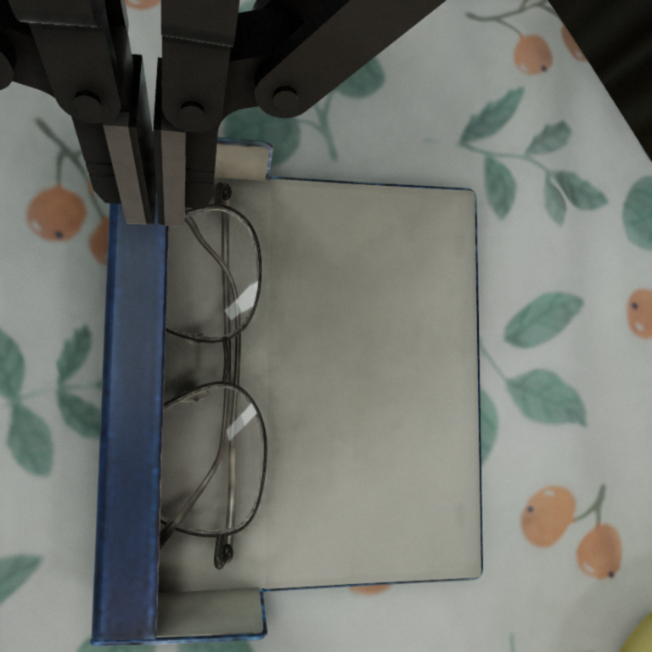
- In three-dimensional space, how far apart are the point at (503,376) and the point at (626,570)? Answer in a sentence.
- The point at (503,376) and the point at (626,570) sit about 9.8 cm from each other.
- What's the range from the camera to the point at (40,441)? Answer in a sentence.
- Along the camera's viewing axis, the point at (40,441) is 20.5 cm out.
- What's the range from the camera to the point at (643,122)? Answer in a sentence.
- From the lens, the point at (643,122) is about 46.8 cm away.
- Which of the point at (265,454) or the point at (626,570) is the shorter distance from the camera? Answer in a sentence.
- The nearer to the camera, of the point at (265,454) and the point at (626,570), is the point at (265,454).
